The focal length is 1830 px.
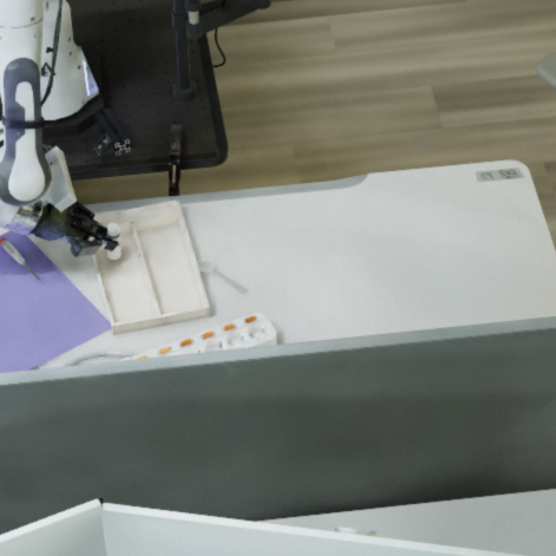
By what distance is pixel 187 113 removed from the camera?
11.804 feet

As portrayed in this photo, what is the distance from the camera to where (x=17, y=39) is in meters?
2.965

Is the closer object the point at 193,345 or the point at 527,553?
the point at 527,553

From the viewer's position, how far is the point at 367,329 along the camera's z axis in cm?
324.3

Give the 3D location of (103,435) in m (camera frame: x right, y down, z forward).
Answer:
(-0.263, 0.237, 2.759)

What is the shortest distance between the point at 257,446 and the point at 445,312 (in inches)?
23.12

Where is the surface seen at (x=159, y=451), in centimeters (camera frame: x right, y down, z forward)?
(-18.1, 26.6, 280.5)

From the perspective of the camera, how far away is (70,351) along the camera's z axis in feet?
10.547

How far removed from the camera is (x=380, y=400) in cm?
278.5

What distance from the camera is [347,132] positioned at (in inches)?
184.20

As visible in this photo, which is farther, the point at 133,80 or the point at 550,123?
the point at 550,123

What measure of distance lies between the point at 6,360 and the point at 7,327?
0.261 ft

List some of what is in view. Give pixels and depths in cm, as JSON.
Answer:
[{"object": "purple paper", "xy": [10, 308], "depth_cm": 328.4}, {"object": "box", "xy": [158, 252], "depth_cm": 337.7}]

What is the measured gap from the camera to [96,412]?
2.719m

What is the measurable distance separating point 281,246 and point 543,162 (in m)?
1.393

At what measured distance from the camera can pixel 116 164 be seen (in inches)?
138.04

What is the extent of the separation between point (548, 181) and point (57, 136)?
1.484 m

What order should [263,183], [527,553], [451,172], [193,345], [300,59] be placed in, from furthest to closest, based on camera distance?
[300,59] → [263,183] → [451,172] → [193,345] → [527,553]
